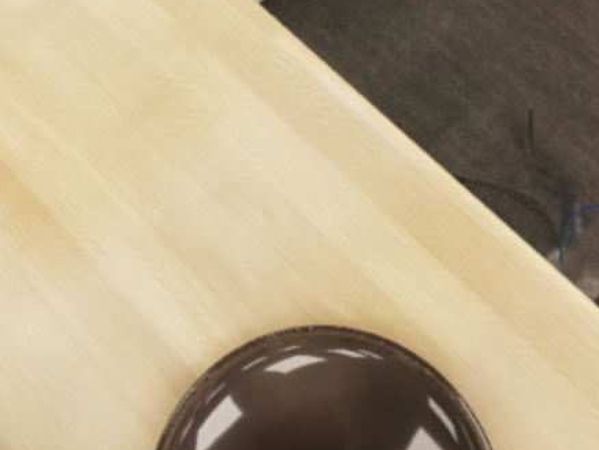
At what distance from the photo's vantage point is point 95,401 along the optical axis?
0.144 m

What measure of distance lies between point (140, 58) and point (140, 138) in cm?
4.4

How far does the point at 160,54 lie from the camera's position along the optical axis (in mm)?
207

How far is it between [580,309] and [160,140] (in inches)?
7.81

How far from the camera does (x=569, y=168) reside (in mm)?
1010

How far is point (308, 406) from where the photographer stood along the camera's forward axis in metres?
0.120

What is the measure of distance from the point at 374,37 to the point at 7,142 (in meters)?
1.099

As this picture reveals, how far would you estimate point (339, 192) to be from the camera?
182mm

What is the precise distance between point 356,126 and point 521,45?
1.166 meters

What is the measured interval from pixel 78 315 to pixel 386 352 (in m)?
0.126

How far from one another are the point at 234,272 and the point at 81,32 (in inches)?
5.82

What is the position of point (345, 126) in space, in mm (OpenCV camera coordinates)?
(20, -43, 195)

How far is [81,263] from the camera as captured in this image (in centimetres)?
16.5

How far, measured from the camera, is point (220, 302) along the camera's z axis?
0.161m

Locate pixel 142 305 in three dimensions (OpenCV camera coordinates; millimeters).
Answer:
(-67, 35, 159)

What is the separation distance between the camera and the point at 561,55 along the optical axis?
3.721ft

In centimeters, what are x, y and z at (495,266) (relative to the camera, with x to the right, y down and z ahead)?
(8.3, 2.0, 17.1)

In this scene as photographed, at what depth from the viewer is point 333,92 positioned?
0.661ft
